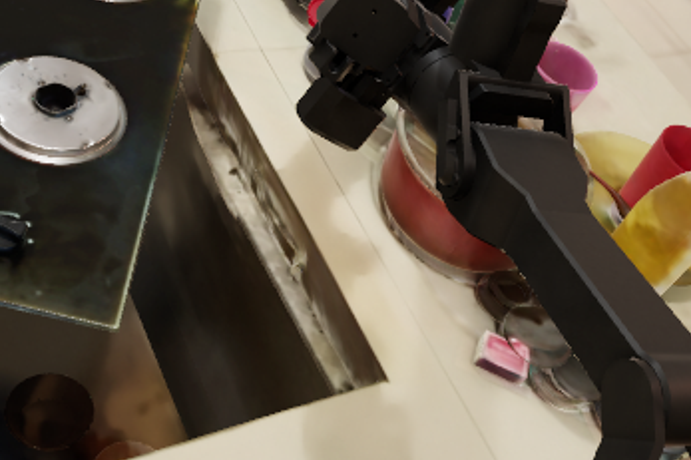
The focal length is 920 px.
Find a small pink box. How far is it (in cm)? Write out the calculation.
Pixel: (494, 349)
Edges: (478, 345), (527, 370)
Size in the image = sqrt((527 - 478)^2 + (370 - 345)^2) = 55 px
Actual size ≈ 5.4 cm
Distance = focal length * actual size / size in the image = 920 * 5.4 / 55 = 90.3 cm
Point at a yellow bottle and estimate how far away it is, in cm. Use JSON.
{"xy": [652, 228], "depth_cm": 87.4}
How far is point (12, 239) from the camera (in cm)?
74.8
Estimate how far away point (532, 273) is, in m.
0.480
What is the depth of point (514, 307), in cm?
94.2
